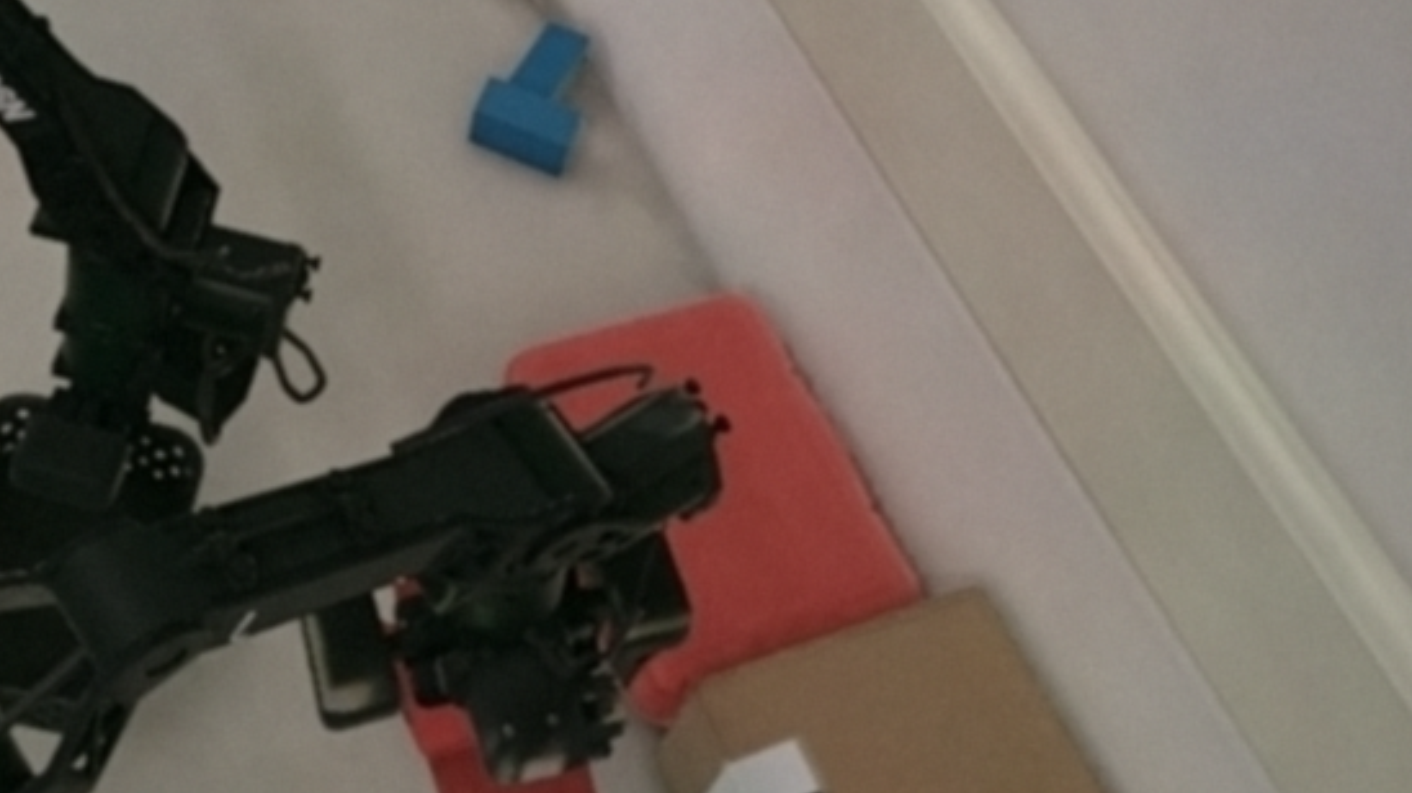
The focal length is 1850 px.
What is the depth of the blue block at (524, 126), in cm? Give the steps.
Physical size ≈ 8.3 cm
Opposite edges: (474, 106), (572, 146)
Apparent size = sqrt((572 - 474)^2 + (146 - 106)^2) = 106 px
Depth = focal length * physical size / apparent size = 1850 * 8.3 / 106 = 144.9 cm
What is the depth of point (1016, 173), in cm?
102.1
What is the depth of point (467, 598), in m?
0.782
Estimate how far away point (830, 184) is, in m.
1.271
